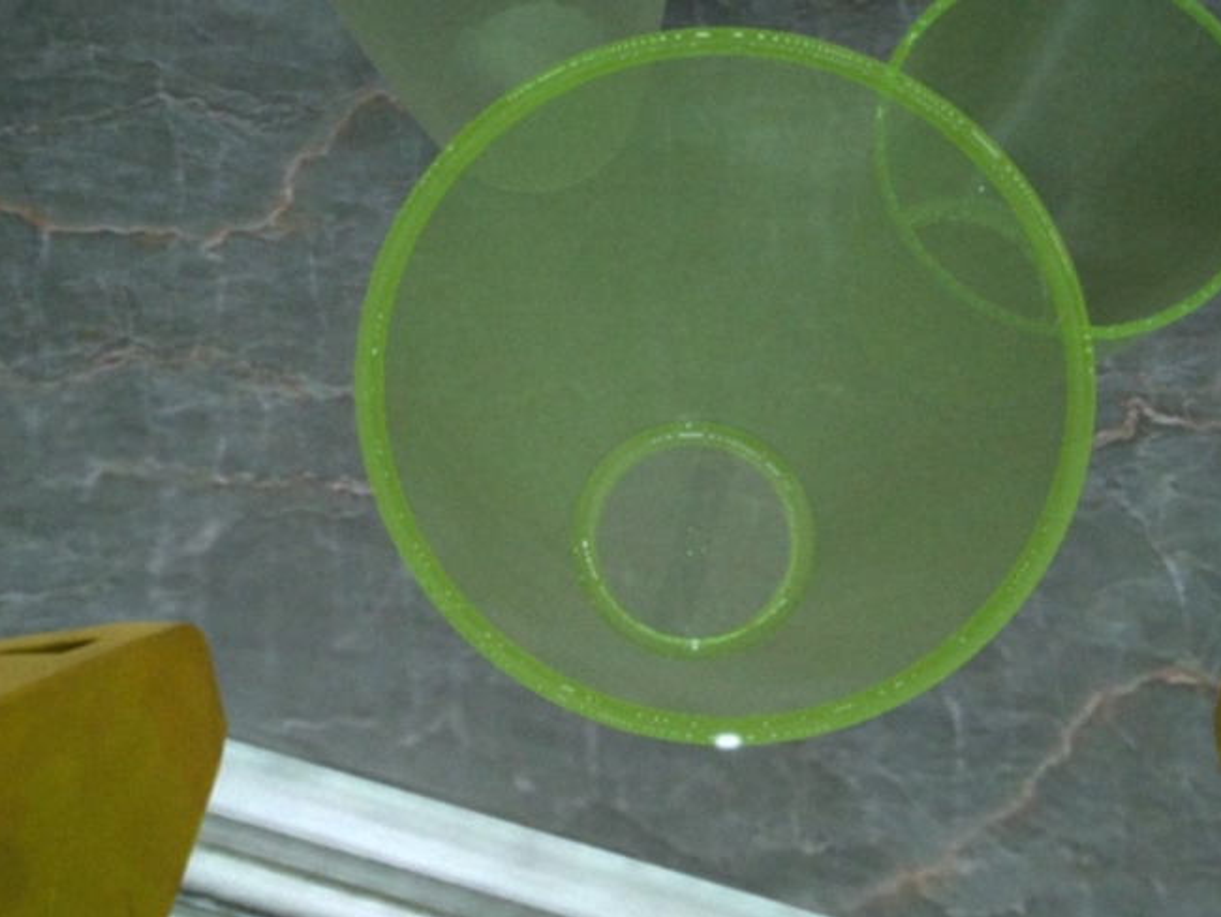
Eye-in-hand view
Determine the physical width of the green clear cup at [695, 290]. Measure in millimeters. Number only.
84

Please tell me the depth of the green clear cup at [695, 290] as seen from the camera. Measure in millimeters. Number only.
187

